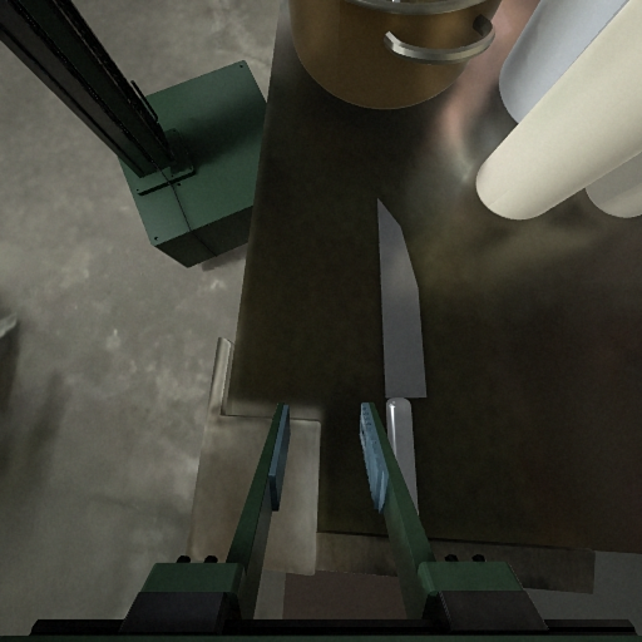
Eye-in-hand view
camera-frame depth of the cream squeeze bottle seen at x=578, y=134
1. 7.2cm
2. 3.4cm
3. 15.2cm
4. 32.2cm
3. 15.2cm
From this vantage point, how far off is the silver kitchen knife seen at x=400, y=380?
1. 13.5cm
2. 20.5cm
2. 20.5cm
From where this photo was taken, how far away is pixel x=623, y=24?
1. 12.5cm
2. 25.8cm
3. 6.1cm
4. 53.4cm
1. 12.5cm
